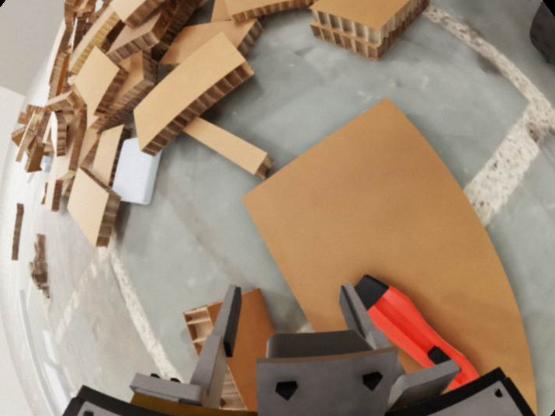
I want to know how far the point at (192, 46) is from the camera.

~31.6 centimetres

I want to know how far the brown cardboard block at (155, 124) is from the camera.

~27.0 centimetres

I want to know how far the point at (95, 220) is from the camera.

~30.2 centimetres

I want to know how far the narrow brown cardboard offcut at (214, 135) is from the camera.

~26.2 centimetres

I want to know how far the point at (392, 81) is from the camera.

~22.3 centimetres

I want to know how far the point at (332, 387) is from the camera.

~3.4 centimetres

